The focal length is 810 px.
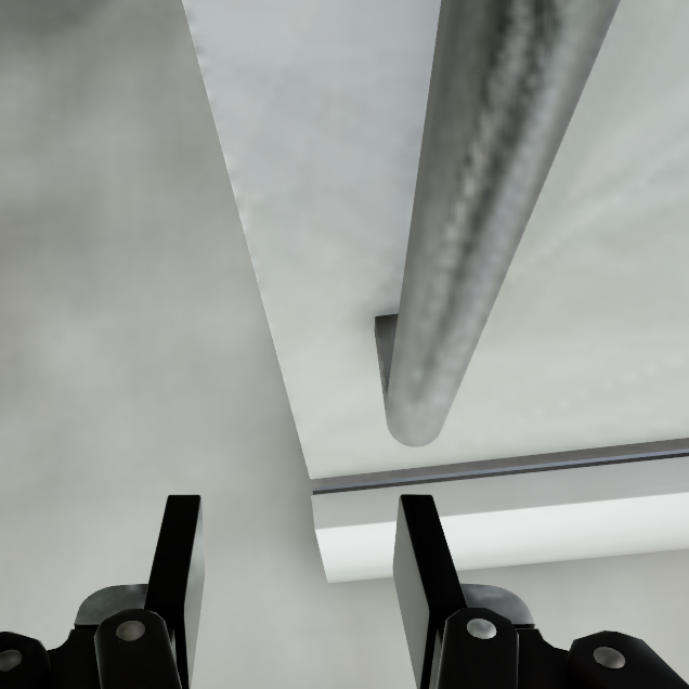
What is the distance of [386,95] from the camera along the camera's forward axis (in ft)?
0.457

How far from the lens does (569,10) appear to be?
74mm

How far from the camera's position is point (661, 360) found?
29.9 centimetres

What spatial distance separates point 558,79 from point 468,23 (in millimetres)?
11

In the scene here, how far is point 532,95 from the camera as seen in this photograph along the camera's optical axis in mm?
84

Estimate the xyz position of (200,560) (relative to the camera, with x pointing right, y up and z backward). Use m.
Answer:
(-0.030, -0.045, -0.163)

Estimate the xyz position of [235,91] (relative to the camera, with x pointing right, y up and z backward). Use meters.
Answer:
(-0.018, 0.040, -0.133)

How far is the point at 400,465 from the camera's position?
0.419 meters

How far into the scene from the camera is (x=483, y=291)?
0.422ft

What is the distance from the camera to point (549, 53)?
7.8 centimetres

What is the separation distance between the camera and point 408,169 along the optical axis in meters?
0.161

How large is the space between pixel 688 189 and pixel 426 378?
0.071 metres

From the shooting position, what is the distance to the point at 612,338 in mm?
270

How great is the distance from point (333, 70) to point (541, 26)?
6.1 cm

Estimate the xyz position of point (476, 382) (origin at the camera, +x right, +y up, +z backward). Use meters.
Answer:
(0.047, -0.015, -0.298)

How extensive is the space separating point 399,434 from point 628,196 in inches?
3.12

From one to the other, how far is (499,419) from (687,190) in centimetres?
18.2
